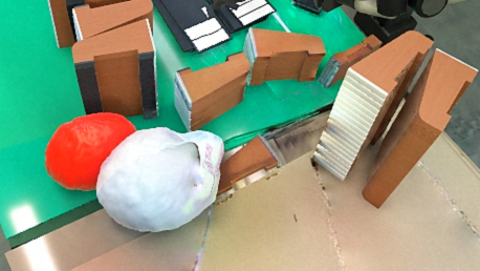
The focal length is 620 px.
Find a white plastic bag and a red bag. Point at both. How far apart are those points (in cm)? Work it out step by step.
White plastic bag: at (175, 186), depth ≈ 111.5 cm
Red bag: at (87, 142), depth ≈ 114.3 cm
Difference across the image ≈ 18.1 cm
Depth difference = 114.3 - 111.5 = 2.8 cm
Distance = √(difference across the image² + depth difference²) = √(18.1² + 2.8²) = 18.3 cm
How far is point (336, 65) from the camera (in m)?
1.356
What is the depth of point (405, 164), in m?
1.119
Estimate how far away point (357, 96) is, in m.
1.088
